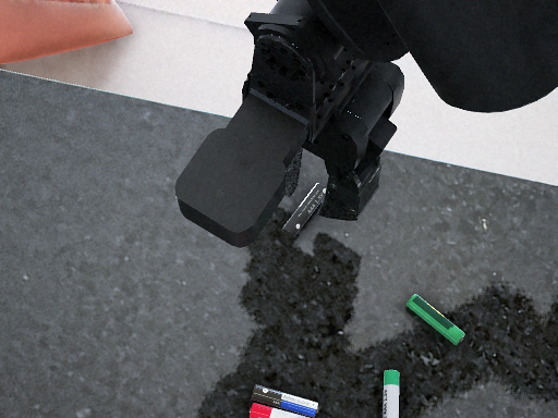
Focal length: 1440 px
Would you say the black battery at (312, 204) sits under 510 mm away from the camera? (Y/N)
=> N
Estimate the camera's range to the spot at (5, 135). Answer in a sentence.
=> The camera is separated from the spot at (5, 135) by 1024 mm.
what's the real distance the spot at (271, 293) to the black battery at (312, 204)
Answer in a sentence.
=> The distance of the spot at (271, 293) from the black battery at (312, 204) is about 69 mm.
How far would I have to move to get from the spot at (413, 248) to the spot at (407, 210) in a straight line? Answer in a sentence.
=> The real-world distance between the spot at (413, 248) and the spot at (407, 210) is approximately 29 mm.
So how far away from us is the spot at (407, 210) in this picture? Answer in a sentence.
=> The picture puts the spot at (407, 210) at a depth of 1010 mm.
